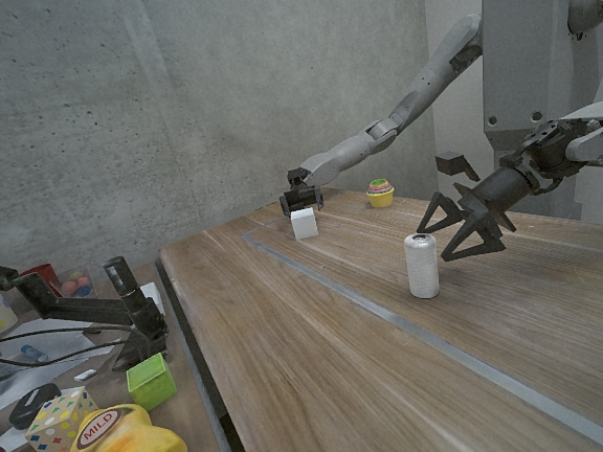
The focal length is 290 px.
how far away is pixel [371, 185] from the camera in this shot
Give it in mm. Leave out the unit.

928

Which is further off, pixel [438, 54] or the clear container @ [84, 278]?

pixel [438, 54]

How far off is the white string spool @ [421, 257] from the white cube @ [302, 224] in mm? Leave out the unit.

421

